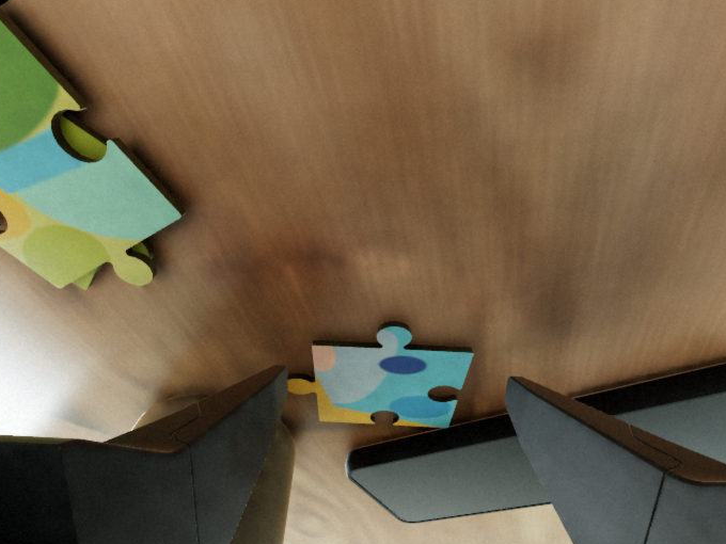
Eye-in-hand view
The black smartphone near <482, 478> lies roughly 9.0 centimeters from the fingertips.
Looking down the gripper's axis, the fingertips are behind the surface at <305, 342> by 1.2 centimeters.
The lateral offset of the surface at <505, 497> from the gripper fingertips is 6.3 centimeters to the right.
The side-to-side move that centers the gripper on the surface at <305, 342> is 3.3 centimeters to the left.
To be level with the surface at <505, 497>, the gripper must still advance 4.4 centimeters.
Aligning the fingers with the surface at <505, 497>, as seen in the wrist camera, takes a vertical move of 8.9 centimeters down.
